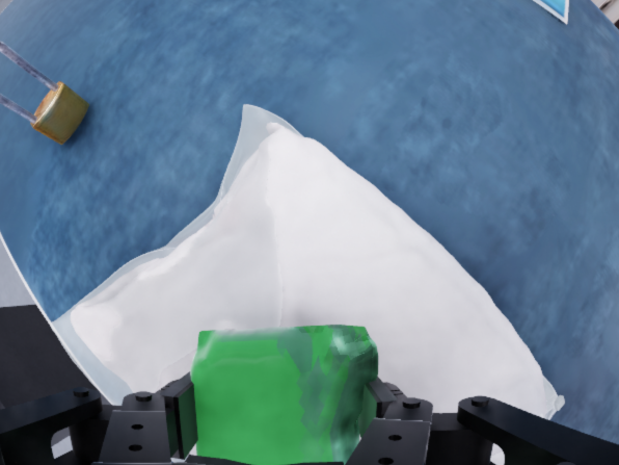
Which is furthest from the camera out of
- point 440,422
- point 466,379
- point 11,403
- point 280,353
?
point 11,403

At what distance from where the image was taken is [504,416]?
6.1 centimetres

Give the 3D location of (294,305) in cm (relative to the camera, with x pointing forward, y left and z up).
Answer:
(13.9, 0.6, -3.1)

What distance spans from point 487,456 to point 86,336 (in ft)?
0.614

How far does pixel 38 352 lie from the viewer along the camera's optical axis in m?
0.263

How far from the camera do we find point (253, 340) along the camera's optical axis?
0.333 ft

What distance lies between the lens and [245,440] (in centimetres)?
9.2

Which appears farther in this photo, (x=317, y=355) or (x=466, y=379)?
(x=466, y=379)

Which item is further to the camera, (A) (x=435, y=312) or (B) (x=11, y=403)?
(B) (x=11, y=403)

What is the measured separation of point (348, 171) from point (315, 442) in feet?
0.387

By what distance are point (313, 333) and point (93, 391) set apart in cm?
7.4

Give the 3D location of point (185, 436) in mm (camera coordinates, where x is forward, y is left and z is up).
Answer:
(84, 38, -63)

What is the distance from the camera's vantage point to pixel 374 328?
142 mm

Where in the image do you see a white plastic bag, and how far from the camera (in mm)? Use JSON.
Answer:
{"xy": [202, 284], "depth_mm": 140}

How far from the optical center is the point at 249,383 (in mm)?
95

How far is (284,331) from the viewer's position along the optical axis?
0.106 m

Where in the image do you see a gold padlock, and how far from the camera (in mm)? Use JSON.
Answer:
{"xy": [47, 118], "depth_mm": 163}

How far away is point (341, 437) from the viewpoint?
0.096m

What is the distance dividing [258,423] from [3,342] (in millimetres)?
332
